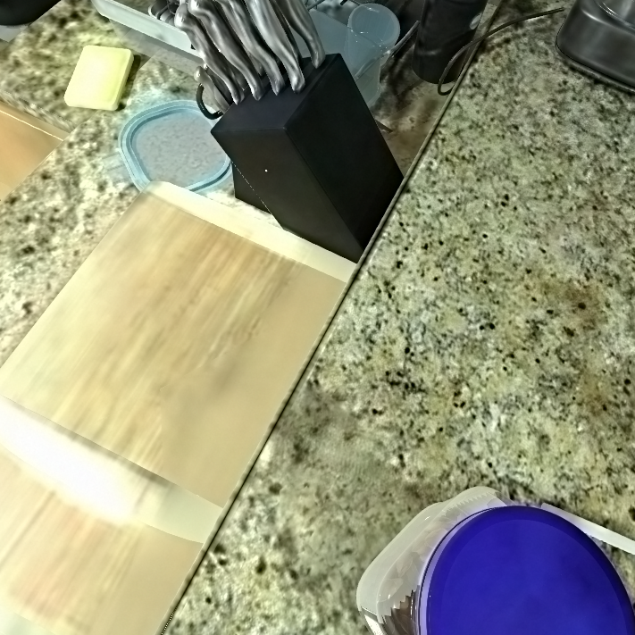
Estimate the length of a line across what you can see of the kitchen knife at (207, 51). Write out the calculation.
True size ≈ 11.4 cm
Endpoints: (176, 9), (242, 99)
Size in the image = √((242 - 176)² + (99 - 9)²) = 112 px
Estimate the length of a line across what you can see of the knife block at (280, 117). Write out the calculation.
True size ≈ 16.8 cm
Endpoints: (222, 148), (354, 80)
Size in the image = √((354 - 222)² + (148 - 80)²) = 148 px
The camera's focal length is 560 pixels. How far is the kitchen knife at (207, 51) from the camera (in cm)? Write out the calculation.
Distance = focal length · true size / size in the image = 560 · 11.4 / 112 = 57.0 cm
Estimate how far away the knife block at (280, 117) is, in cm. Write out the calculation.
Distance = focal length · true size / size in the image = 560 · 16.8 / 148 = 63.6 cm
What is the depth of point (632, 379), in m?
0.575
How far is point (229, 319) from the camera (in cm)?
65.9
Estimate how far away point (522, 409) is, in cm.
54.7
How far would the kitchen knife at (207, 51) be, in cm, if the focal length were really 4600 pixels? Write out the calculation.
Distance = focal length · true size / size in the image = 4600 · 11.4 / 112 = 468.2 cm
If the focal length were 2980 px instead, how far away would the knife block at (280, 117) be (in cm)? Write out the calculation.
Distance = focal length · true size / size in the image = 2980 · 16.8 / 148 = 338.3 cm
